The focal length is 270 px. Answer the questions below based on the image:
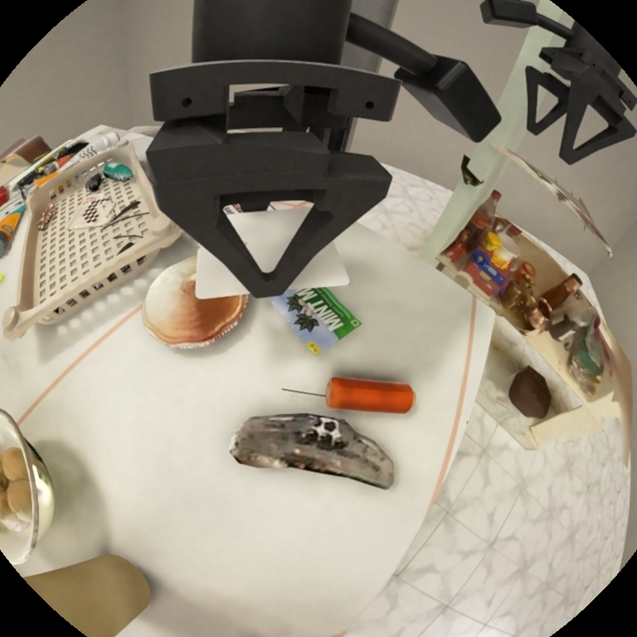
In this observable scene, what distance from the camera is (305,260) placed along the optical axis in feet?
0.36

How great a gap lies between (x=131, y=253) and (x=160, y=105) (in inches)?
6.17

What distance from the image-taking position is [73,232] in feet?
0.69

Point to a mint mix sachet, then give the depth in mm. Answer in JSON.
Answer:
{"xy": [307, 306], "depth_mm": 198}

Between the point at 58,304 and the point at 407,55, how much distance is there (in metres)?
0.26

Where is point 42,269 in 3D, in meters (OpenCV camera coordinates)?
(-0.292, -0.051, 0.177)

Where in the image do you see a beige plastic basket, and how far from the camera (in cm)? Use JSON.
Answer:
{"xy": [31, 311], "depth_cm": 12.1}

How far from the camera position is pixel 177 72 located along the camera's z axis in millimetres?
36

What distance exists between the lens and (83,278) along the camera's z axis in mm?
144

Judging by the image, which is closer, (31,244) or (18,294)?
(18,294)

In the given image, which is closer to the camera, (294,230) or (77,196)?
(294,230)

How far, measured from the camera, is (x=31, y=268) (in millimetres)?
171

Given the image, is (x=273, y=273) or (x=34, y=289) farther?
(x=34, y=289)

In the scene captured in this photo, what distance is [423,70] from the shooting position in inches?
2.96

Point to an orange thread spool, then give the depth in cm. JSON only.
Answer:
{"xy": [399, 393], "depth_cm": 15.7}

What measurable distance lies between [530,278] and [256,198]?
0.91 metres

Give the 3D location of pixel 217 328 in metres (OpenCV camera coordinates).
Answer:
(-0.065, 0.006, 0.168)

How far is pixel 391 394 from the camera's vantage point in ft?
0.51

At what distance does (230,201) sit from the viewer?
7.2 cm

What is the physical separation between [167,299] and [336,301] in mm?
124
